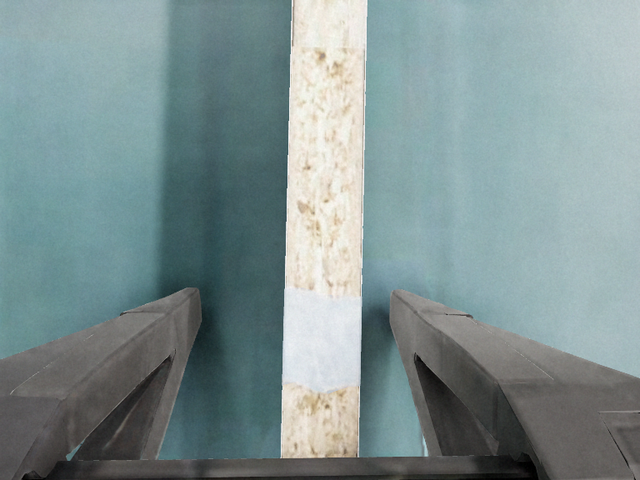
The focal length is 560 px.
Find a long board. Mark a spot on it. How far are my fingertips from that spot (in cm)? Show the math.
Where the fingertips would meet: at (298, 297), depth ~ 16.3 cm
Long board: at (327, 169), depth ~ 12.0 cm
Forward = object depth - fingertip depth = 12.0 - 16.3 = -4.3 cm
Right of the fingertips ~ 0.8 cm
Down from the fingertips ~ -3.2 cm
Total distance = sqrt(forward**2 + right**2 + down**2) = sqrt((-4.3)**2 + 0.8**2 + (-3.2)**2) = 5.4 cm
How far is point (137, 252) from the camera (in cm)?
17.0
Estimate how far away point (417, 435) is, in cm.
17.0
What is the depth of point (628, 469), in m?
0.07
